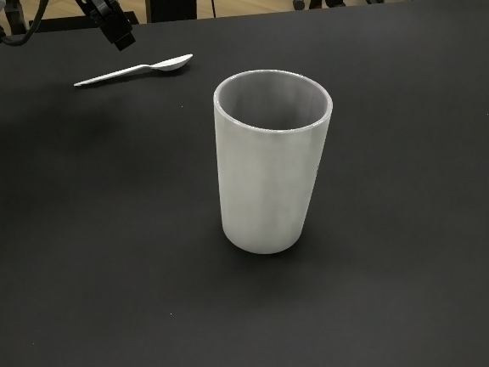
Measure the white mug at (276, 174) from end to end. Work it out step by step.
True span ≈ 14.5 cm
Opposite edges: (271, 69), (281, 251)
Apparent span = √((281 - 271)² + (251 - 69)²) = 182 px
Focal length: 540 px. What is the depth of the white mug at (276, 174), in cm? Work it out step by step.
Depth = focal length × true span / apparent span = 540 × 14.5 / 182 = 43.0 cm
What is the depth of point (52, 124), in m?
0.561
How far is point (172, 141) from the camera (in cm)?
55.0
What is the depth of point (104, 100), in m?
0.601
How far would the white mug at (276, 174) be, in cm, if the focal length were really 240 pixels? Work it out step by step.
Depth = focal length × true span / apparent span = 240 × 14.5 / 182 = 19.1 cm
